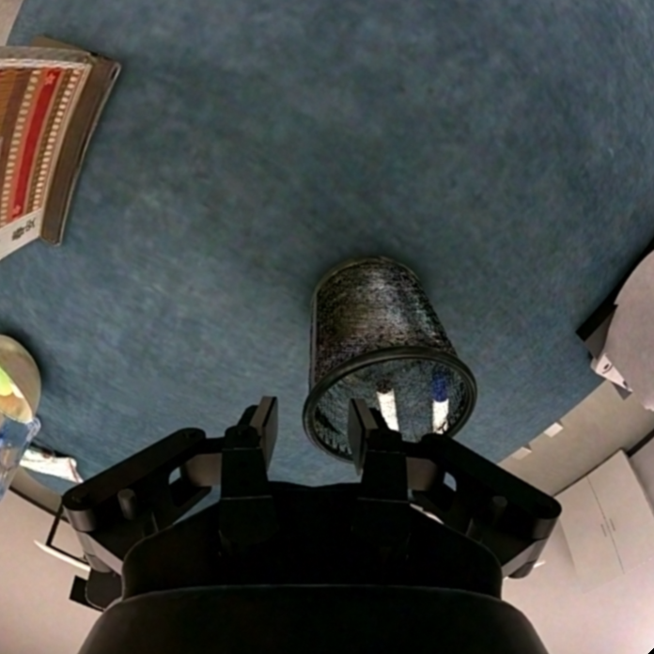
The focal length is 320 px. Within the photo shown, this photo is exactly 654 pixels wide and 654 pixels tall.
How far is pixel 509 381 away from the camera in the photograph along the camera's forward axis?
0.29 meters

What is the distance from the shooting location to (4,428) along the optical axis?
0.884 feet

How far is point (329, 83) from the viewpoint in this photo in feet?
0.47

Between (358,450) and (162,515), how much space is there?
78 mm

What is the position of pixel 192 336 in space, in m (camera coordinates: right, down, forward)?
(-0.108, 0.008, 0.244)

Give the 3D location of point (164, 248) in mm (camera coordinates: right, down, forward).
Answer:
(-111, -54, 198)

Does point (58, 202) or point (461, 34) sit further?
point (58, 202)

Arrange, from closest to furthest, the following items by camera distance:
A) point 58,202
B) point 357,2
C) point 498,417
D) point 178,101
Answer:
point 357,2 < point 178,101 < point 58,202 < point 498,417

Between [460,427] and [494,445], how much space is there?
27.1cm

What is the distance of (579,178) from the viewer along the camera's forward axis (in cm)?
16.8

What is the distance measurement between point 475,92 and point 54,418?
1.869 feet

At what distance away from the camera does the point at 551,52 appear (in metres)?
0.12

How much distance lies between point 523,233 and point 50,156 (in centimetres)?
33.7

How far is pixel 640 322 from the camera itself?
0.19m

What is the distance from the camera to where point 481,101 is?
0.477 feet

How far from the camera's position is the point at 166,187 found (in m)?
0.17

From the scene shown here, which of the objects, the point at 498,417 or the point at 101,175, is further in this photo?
the point at 498,417

